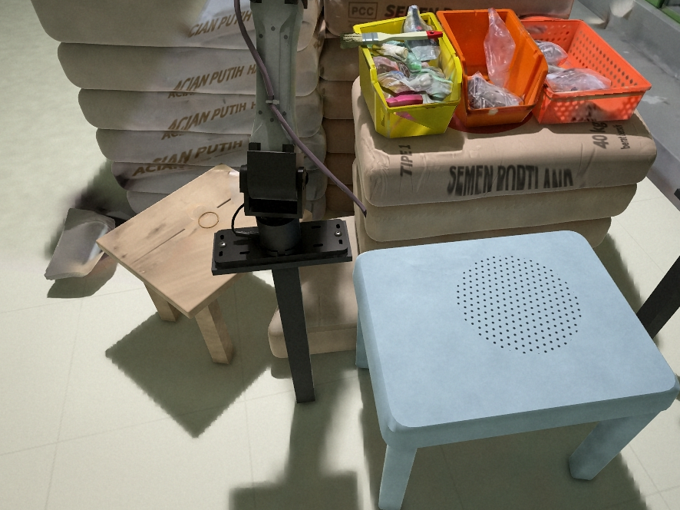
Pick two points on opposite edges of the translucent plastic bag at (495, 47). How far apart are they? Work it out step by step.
Real span ≈ 6.6 cm
Edge pixels: (483, 46), (514, 50)
Span in pixels = √((514 − 483)² + (50 − 46)²) = 31 px
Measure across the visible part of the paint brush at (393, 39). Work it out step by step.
Real span ≈ 15.8 cm
Edge pixels: (340, 40), (423, 39)
Span in pixels = √((423 − 340)² + (40 − 39)²) = 83 px
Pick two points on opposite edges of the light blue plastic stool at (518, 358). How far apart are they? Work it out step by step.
Real span ≈ 46.0 cm
Edge pixels: (371, 382), (650, 337)
Span in pixels = √((650 − 371)² + (382 − 337)²) = 283 px
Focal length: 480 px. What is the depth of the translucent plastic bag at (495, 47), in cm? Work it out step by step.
Depth = focal length × real span ÷ span in pixels = 480 × 6.6 ÷ 31 = 102.2 cm
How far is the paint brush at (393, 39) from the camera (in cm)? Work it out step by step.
Depth = focal length × real span ÷ span in pixels = 480 × 15.8 ÷ 83 = 91.4 cm
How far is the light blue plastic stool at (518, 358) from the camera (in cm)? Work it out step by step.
Depth = focal length × real span ÷ span in pixels = 480 × 46.0 ÷ 283 = 78.0 cm
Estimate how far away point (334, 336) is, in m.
1.111
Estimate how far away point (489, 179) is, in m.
0.922
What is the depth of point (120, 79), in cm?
113.2
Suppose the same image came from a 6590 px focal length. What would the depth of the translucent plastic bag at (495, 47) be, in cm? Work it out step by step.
Depth = focal length × real span ÷ span in pixels = 6590 × 6.6 ÷ 31 = 1403.0 cm
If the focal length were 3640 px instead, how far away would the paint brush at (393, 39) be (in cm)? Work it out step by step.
Depth = focal length × real span ÷ span in pixels = 3640 × 15.8 ÷ 83 = 692.9 cm
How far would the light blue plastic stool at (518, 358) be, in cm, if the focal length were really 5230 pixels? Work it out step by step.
Depth = focal length × real span ÷ span in pixels = 5230 × 46.0 ÷ 283 = 850.1 cm
